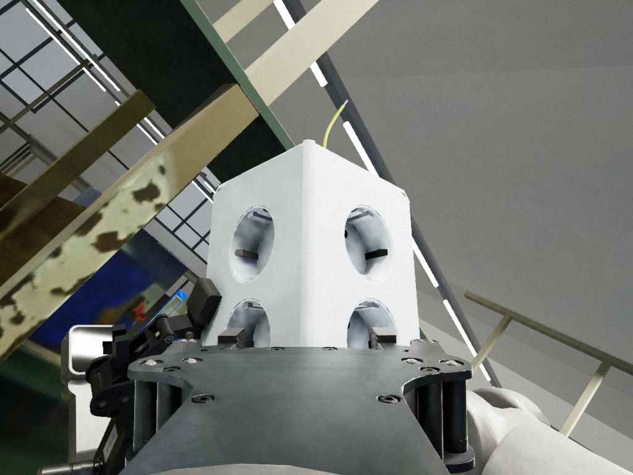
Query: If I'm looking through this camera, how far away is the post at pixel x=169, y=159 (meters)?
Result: Approximately 0.381 m.
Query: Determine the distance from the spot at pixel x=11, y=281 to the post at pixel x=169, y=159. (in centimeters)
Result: Approximately 17.9 cm.
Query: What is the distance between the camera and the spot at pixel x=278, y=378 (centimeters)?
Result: Approximately 9.0 cm.
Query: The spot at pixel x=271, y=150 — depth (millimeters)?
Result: Approximately 488 mm.
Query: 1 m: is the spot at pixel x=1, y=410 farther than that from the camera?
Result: No.
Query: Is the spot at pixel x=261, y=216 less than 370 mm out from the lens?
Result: Yes.
